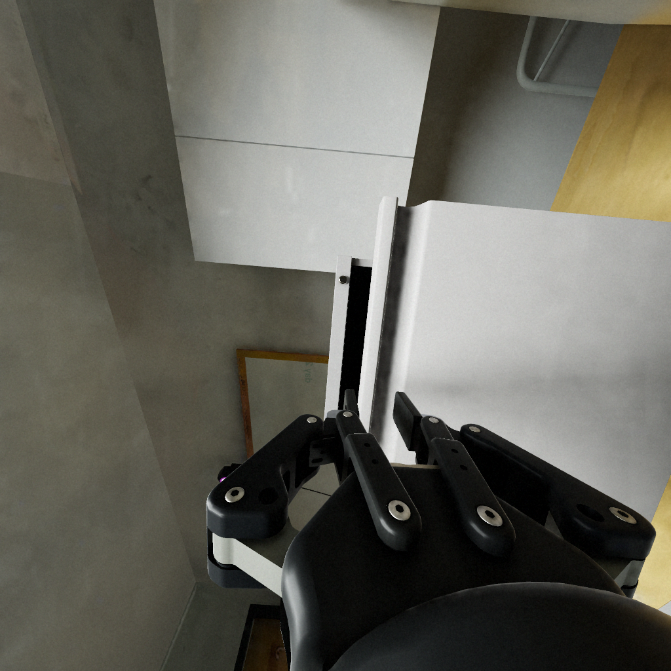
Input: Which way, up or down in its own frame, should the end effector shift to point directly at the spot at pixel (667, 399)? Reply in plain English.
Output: The gripper should go down.
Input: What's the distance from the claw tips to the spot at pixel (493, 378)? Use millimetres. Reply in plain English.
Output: It measures 113 millimetres.
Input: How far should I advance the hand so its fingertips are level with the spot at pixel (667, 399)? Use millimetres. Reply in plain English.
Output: Around 28 millimetres to go.
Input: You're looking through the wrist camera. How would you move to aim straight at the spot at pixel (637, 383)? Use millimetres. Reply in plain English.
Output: About 234 millimetres right and 2 millimetres up.
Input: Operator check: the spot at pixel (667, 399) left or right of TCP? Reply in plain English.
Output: I'd say right.
